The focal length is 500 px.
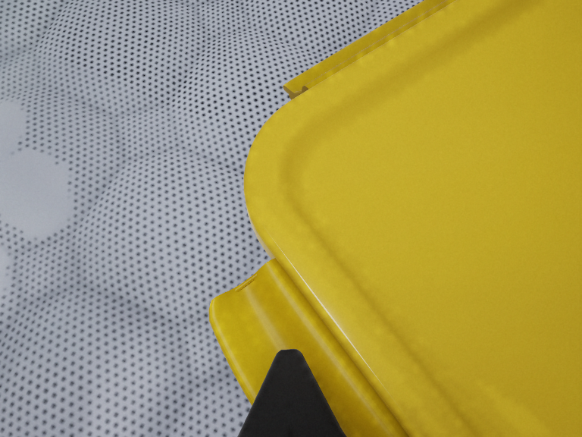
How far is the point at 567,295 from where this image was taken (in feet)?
0.435

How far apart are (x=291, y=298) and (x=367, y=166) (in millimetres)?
46

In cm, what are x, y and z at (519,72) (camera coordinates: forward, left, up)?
(16.1, -7.4, 4.7)

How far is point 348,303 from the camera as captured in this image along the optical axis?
130mm

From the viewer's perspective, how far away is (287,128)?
0.151 m

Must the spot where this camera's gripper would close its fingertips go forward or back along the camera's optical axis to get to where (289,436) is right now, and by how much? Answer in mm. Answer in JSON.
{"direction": "back", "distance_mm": 36}

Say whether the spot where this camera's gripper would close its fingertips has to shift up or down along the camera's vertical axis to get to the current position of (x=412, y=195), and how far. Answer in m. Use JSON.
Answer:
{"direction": "up", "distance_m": 0.039}

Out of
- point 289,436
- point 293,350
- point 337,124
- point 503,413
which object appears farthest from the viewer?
point 337,124

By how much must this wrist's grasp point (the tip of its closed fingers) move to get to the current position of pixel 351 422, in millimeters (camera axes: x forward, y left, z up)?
(16, -15, -17)

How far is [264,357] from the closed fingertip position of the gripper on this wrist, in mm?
23

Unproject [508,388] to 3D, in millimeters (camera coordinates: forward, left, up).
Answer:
(124, -54, -42)

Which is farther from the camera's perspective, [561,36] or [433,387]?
[561,36]

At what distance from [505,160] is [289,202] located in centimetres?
6.6

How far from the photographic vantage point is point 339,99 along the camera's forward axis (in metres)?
0.155

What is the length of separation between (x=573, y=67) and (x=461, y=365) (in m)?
0.105

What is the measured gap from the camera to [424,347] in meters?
0.127

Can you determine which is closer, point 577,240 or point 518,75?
point 577,240

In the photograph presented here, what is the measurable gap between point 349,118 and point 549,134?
0.200 ft

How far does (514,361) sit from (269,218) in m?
0.074

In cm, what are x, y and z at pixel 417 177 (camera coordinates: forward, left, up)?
(14.7, -3.7, 1.2)

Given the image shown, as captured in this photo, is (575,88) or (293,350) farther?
(575,88)

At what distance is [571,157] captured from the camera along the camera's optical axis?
149 mm

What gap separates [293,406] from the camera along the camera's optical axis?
3.07 inches

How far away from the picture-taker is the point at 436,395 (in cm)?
12.1

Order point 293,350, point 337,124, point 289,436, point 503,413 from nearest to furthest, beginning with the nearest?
point 289,436
point 293,350
point 503,413
point 337,124

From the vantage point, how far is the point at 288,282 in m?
0.134

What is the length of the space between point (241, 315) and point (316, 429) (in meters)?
0.064
